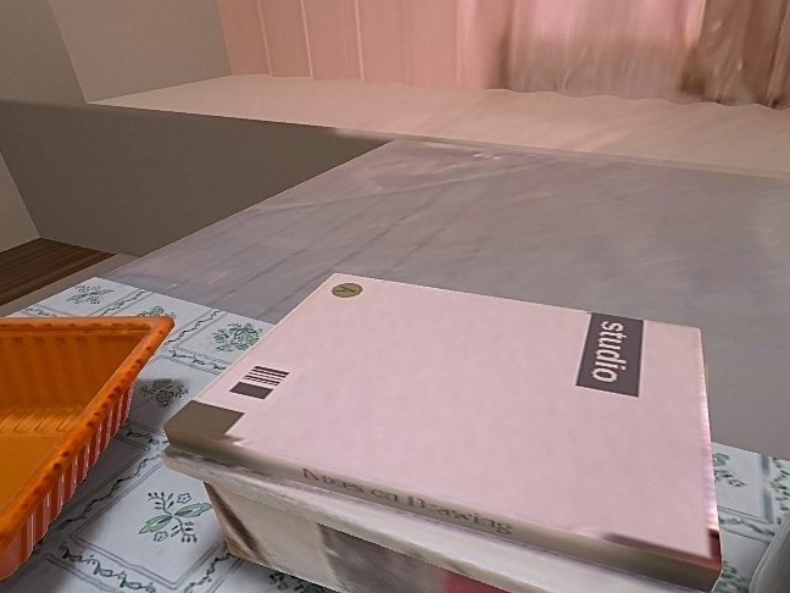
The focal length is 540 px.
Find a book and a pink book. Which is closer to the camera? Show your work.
Book: pixel (602, 589), depth ≈ 19.1 cm
Pink book: pixel (569, 464), depth ≈ 22.1 cm
Compare the depths: 19.1 < 22.1
Closer: book
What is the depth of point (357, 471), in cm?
21.8
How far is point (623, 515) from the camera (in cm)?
20.0
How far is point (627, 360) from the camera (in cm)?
28.1
